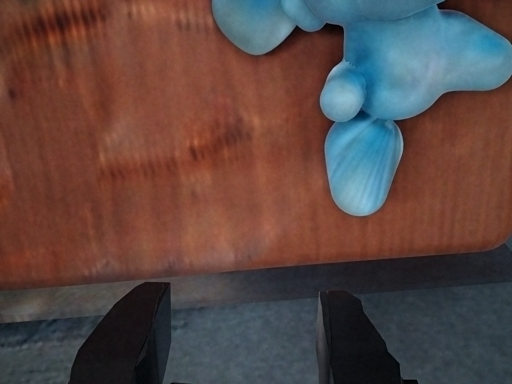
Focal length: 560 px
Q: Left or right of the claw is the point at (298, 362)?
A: Right
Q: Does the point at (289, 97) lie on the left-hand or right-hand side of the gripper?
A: Right
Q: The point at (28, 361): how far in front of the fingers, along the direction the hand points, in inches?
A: ~1.7 inches
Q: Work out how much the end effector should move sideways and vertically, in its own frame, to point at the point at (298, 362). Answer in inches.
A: 0.8 inches to the right; 1.8 inches down
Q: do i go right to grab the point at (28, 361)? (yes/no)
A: No
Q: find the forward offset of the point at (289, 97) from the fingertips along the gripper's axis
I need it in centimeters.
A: ~5.1 centimeters
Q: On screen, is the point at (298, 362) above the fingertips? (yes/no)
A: No
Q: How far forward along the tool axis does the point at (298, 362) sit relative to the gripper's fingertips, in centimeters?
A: ~3.0 centimeters
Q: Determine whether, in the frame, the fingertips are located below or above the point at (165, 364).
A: Above
